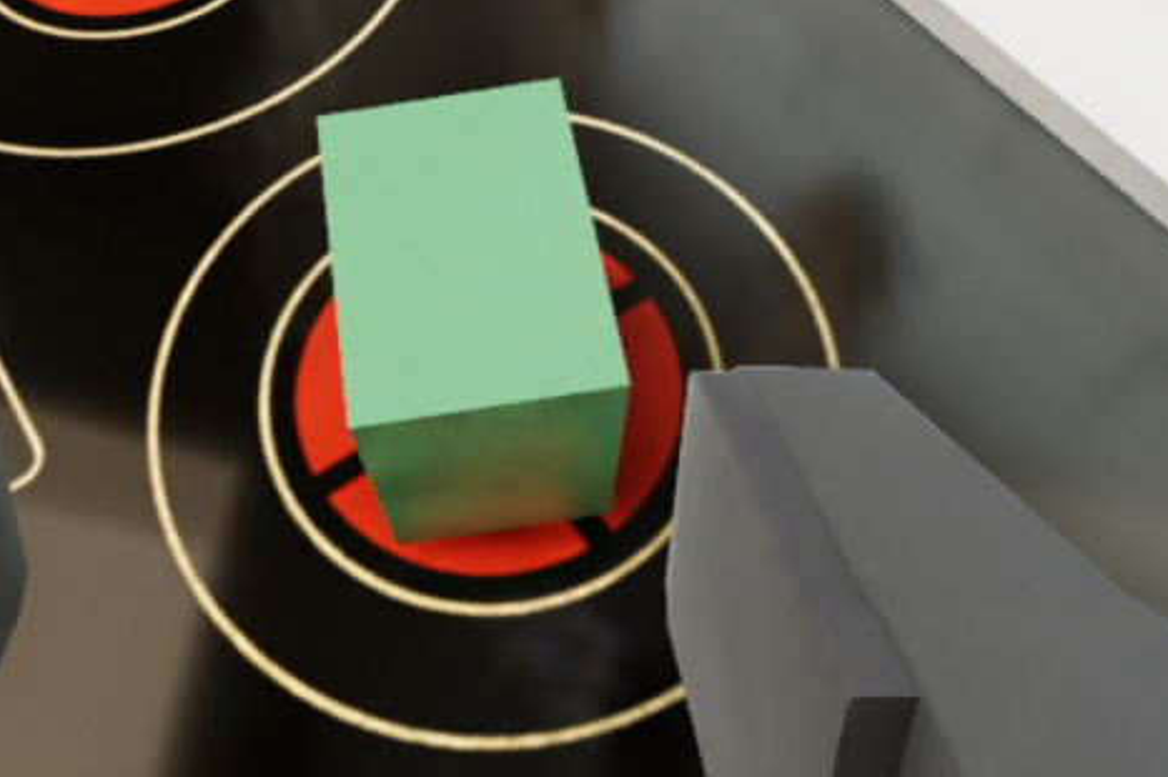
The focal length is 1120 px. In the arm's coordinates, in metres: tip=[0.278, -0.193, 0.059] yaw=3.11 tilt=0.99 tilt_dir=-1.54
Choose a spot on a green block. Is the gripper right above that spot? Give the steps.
Green block: pixel (490, 384)
Spot straight below the gripper: (417, 629)
Gap right in the picture ~ 0.011 m
Gap up in the picture ~ 0.014 m
Picture right, in the arm's axes = (cos(yaw), sin(yaw)) = (cos(3.11), sin(3.11)) = (-1.000, 0.032)
Picture up, in the arm's axes = (-sin(yaw), cos(yaw)) = (-0.032, -1.000)
Move = gap right * picture right + gap up * picture up = 0.011 * (-1.000, 0.032) + 0.014 * (-0.032, -1.000) = (-0.011, -0.014) m
Target = tip + move = (0.278, -0.193) + (-0.011, -0.014) = (0.267, -0.207) m
Distance to move = sqrt((-0.011)**2 + (-0.014)**2) = 0.018 m
Lined up (within 0.02 m)? 0.018 < 0.02, so yes
